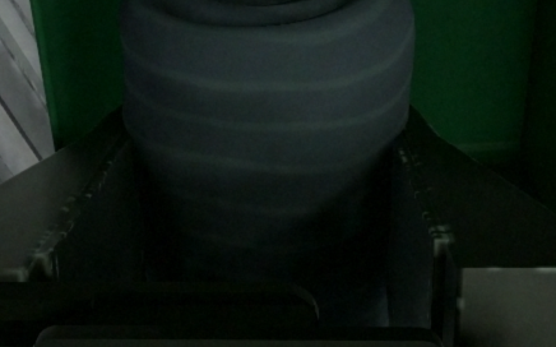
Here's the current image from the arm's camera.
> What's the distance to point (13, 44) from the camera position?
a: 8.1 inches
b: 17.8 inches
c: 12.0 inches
c: 12.0 inches
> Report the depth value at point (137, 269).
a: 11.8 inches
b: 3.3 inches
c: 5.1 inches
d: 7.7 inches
d: 7.7 inches
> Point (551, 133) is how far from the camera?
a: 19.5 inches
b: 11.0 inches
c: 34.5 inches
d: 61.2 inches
b: 11.0 inches
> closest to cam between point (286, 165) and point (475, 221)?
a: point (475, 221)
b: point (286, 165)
a: point (475, 221)
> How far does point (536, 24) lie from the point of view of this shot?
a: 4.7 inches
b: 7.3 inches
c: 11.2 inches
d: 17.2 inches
c: 11.2 inches
